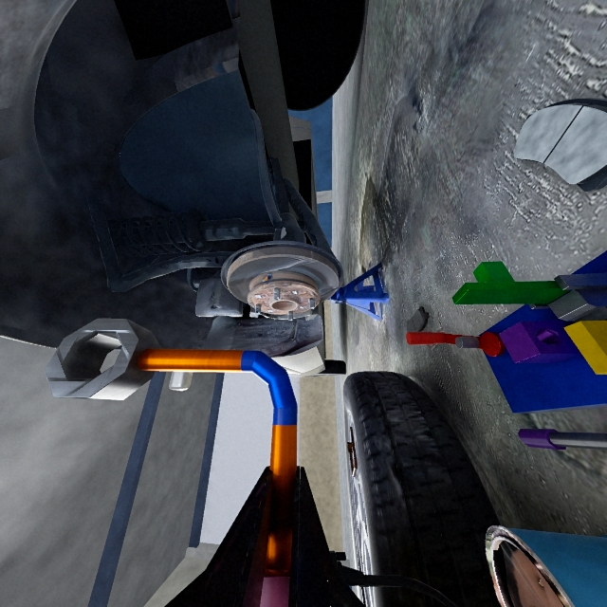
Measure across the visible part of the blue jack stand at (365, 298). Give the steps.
True span ≈ 21.8 cm
Opposite edges: (353, 279), (379, 321)
Span in the image = √((379 - 353)² + (321 - 279)²) = 49 px
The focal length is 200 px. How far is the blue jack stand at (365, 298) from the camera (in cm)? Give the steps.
Distance = focal length · true span / span in the image = 200 · 21.8 / 49 = 89.0 cm
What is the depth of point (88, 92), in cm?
41.5
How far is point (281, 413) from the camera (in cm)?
6.2
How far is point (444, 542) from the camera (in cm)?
24.9
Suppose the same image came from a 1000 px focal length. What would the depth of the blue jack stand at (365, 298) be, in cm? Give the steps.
Distance = focal length · true span / span in the image = 1000 · 21.8 / 49 = 444.9 cm
